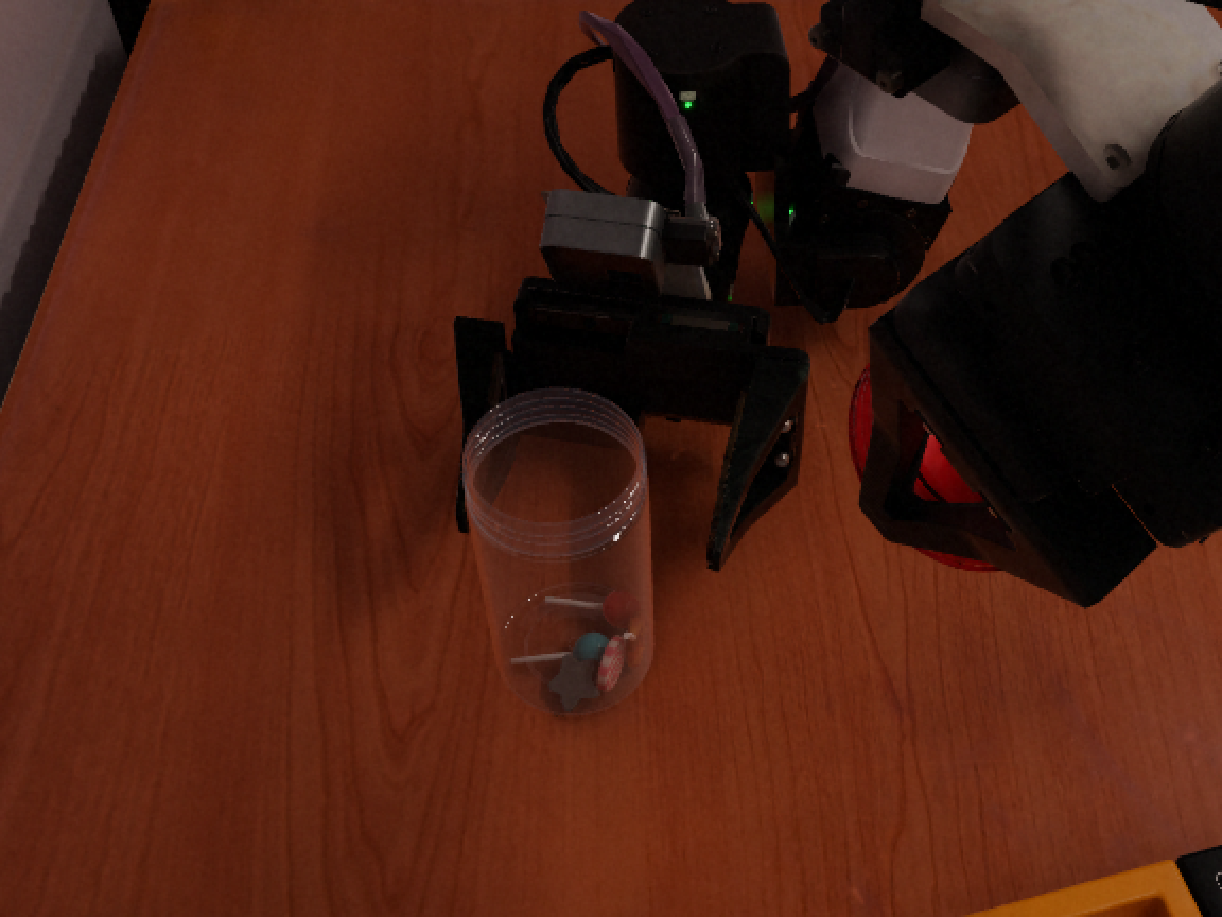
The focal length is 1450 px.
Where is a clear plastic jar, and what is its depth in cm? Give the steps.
Pixel: (563, 599)
Opposite edges: (475, 556), (650, 547)
Apparent size = √((650 - 475)² + (556 - 547)²) = 175 px
Real size ≈ 6.1 cm
Depth = focal length × real size / apparent size = 1450 × 6.1 / 175 = 50.5 cm
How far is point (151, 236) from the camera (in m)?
0.723
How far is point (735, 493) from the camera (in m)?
0.529
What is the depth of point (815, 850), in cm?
52.0
